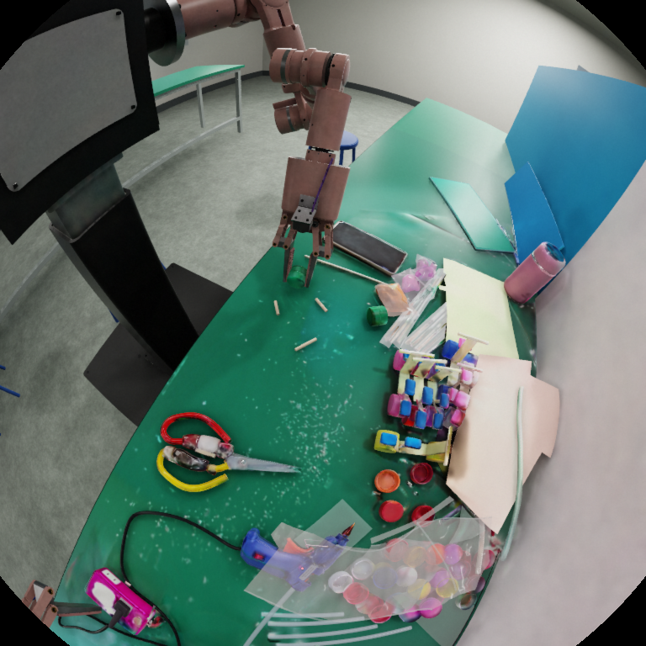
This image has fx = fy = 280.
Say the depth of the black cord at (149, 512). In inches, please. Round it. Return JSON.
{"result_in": 11}
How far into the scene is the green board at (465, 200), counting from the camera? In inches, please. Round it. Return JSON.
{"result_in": 28}
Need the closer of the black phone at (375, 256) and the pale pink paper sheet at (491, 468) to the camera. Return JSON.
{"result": "pale pink paper sheet"}
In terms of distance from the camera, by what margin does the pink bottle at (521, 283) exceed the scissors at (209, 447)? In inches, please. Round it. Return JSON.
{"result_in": 7}
